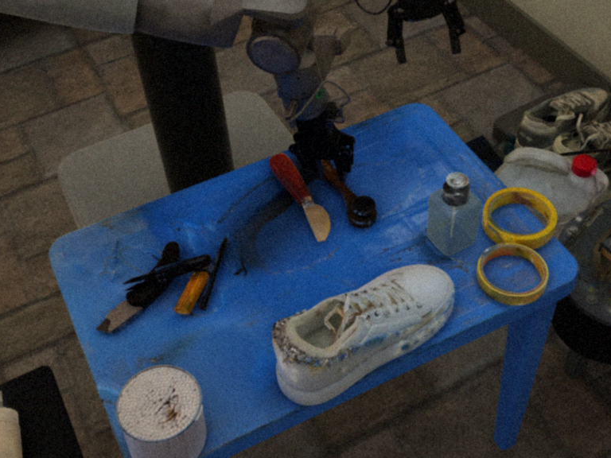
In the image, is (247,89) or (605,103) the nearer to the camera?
(605,103)

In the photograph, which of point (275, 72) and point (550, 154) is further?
point (550, 154)

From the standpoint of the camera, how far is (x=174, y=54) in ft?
4.107

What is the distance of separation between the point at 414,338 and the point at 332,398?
5.00 inches

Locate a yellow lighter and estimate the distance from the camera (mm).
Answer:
(191, 295), 1083 mm

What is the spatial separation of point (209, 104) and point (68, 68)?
1179 mm

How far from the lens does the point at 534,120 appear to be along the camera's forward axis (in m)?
1.842

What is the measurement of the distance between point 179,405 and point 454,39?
1.976ft

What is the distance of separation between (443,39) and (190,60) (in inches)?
49.72

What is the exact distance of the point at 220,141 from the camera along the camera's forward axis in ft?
4.695

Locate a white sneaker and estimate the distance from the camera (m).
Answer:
(382, 323), 0.966 m

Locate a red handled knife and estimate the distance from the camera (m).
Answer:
[322, 219], 1.176 m

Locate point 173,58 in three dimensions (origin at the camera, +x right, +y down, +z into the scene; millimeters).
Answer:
(-205, -265, 1257)

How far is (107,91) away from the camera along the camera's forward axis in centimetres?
228.9

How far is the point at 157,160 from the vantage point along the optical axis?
168.1 centimetres

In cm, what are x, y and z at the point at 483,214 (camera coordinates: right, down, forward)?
(25.2, -2.1, 114.9)

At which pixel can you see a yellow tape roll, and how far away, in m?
[536,241], 1.114 m

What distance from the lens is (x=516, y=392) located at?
1329 mm

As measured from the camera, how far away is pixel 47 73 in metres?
2.363

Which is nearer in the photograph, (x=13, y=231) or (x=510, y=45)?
(x=13, y=231)

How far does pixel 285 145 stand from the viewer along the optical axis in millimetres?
1691

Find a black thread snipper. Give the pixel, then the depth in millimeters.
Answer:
[161,273], 1078 millimeters
